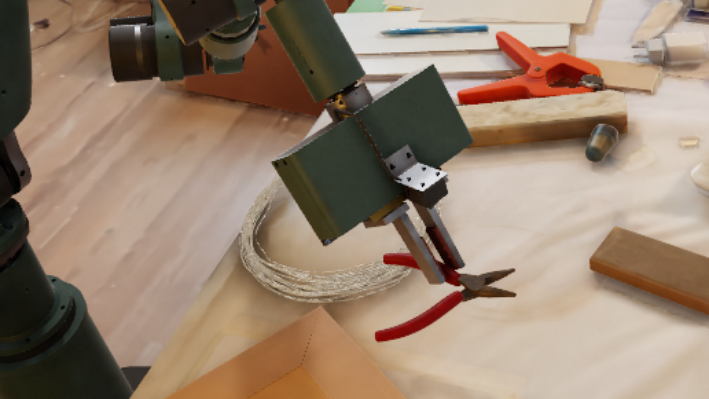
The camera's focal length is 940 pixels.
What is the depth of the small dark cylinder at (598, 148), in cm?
98.6
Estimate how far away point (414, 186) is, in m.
0.713
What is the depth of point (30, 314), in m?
1.193
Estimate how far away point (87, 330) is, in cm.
126.0
